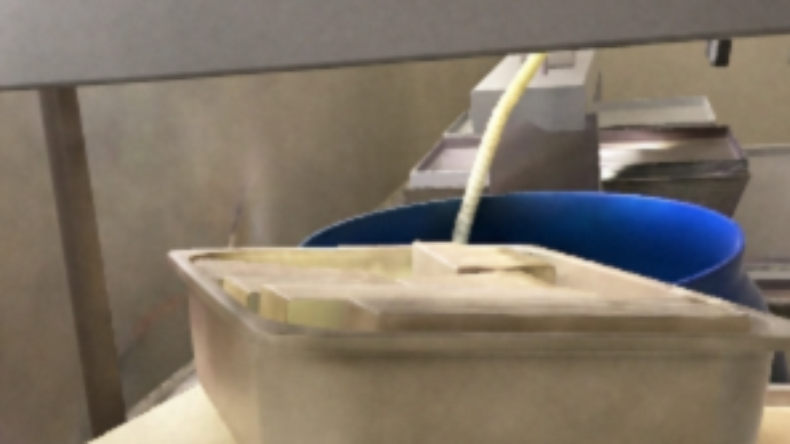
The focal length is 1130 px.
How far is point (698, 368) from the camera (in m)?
0.577
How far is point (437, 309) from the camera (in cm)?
57.8
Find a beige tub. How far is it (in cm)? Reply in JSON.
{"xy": [368, 442], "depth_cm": 55.3}
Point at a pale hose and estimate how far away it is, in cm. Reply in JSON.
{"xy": [533, 67], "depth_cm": 147.5}
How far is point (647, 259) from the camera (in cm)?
137.8
